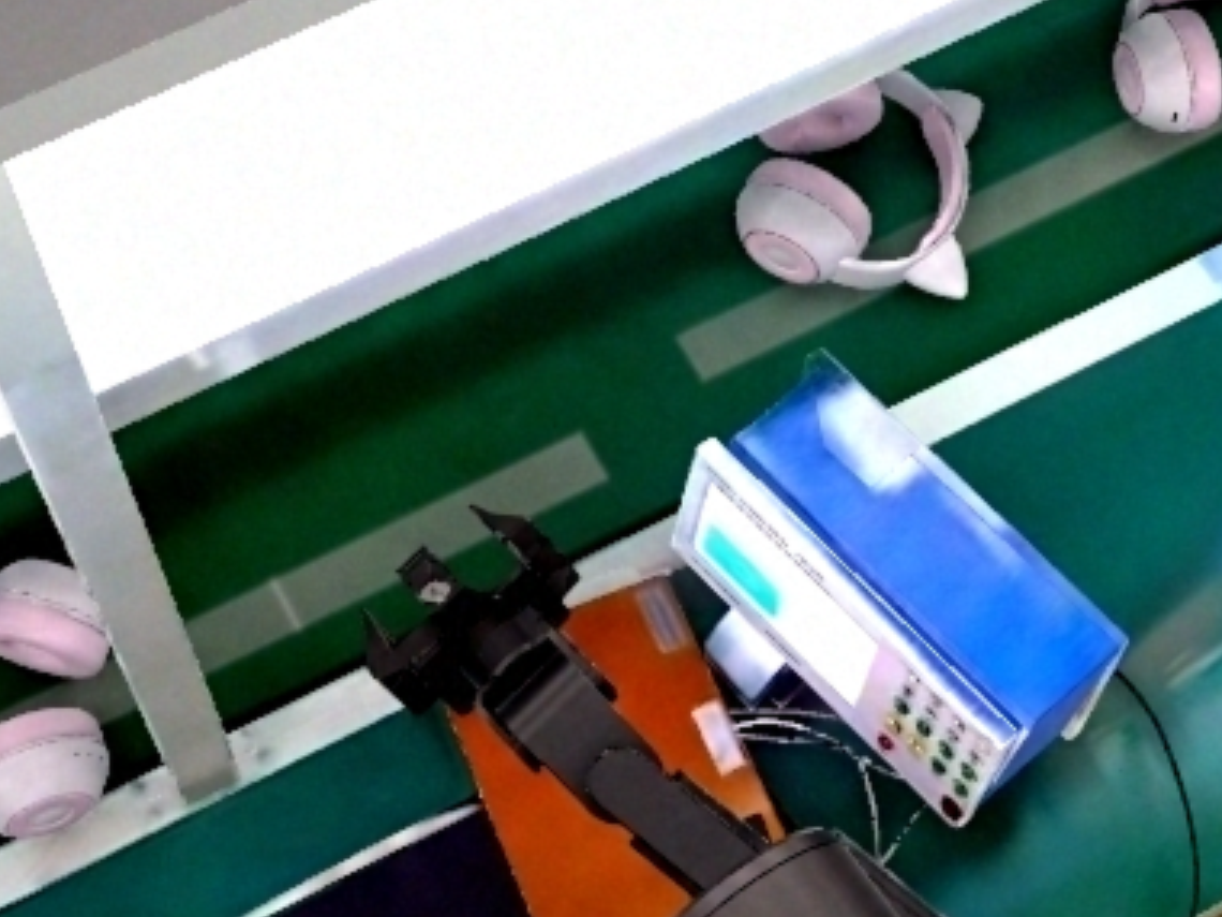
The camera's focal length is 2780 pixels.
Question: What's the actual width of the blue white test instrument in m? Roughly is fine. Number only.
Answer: 0.2

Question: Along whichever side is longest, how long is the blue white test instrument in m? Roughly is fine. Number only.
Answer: 0.3

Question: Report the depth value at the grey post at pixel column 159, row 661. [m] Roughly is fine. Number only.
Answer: 1.7

